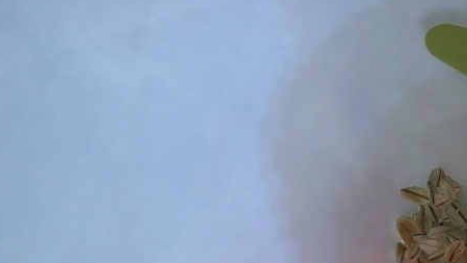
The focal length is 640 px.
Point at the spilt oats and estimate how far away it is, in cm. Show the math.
Position in the image: (442, 235)
Edges: (432, 262), (439, 168)
Apparent span = √((439 - 432)² + (262 - 168)²) = 94 px
Physical span ≈ 3.3 cm
Distance from the camera = focal length × physical span / apparent span = 640 × 3.3 / 94 = 22.5 cm
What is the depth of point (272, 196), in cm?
21.8
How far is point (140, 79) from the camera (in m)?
0.215
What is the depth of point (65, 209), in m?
0.213
